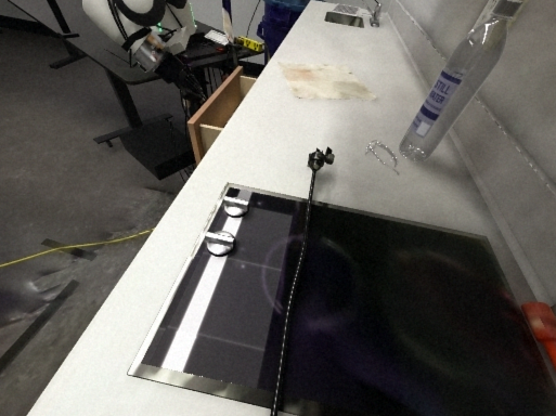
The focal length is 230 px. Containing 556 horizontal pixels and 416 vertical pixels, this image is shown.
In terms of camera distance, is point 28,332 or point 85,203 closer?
point 28,332

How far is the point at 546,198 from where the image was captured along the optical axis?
37.5cm

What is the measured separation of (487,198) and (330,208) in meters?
0.359

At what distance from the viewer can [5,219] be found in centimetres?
134.8

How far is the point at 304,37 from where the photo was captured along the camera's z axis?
114.6cm

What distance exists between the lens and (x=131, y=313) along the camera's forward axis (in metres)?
0.294

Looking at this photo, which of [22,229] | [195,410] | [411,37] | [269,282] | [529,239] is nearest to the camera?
[195,410]

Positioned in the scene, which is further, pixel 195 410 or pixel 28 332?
pixel 28 332

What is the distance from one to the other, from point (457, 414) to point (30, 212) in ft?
6.563

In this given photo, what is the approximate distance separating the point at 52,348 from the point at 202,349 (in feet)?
3.875

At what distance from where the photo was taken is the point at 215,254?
1.117ft

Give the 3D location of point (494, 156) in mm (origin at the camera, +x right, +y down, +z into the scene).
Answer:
(476, -113, 496)

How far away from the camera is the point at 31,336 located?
3.308 feet

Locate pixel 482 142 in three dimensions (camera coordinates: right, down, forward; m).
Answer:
(0.488, -0.156, 0.539)

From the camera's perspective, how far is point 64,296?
1117 millimetres

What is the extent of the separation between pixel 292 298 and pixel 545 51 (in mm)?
687

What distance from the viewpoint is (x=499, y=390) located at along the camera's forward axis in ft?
0.880
